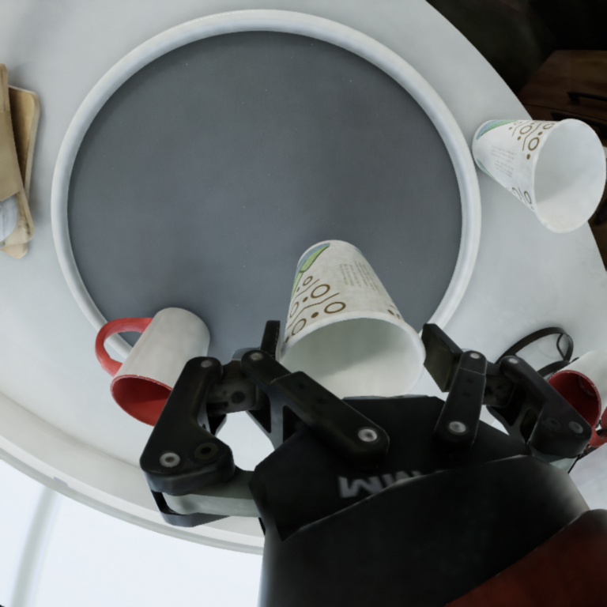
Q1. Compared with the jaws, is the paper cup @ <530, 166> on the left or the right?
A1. Right, judging by the image.

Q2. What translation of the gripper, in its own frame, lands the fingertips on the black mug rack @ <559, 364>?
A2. The hand-frame displacement from the fingertips to the black mug rack @ <559, 364> is 36.7 centimetres right, 13.2 centimetres down and 13.5 centimetres forward.

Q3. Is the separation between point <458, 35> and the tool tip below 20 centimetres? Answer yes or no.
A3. no

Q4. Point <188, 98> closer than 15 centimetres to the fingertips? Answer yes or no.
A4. no

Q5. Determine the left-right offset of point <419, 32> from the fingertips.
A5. Close to 7.7 centimetres right.

